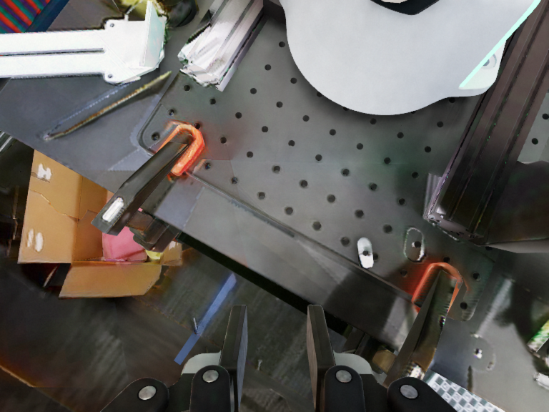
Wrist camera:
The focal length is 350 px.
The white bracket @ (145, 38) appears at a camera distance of 0.280m.
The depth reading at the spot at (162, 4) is 0.298m.
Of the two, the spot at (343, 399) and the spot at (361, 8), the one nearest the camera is the spot at (343, 399).
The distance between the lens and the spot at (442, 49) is 0.204m.
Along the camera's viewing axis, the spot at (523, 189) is 0.243m out.
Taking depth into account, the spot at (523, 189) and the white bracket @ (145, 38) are 0.306m apart.
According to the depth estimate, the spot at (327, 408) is 0.100m from the camera.
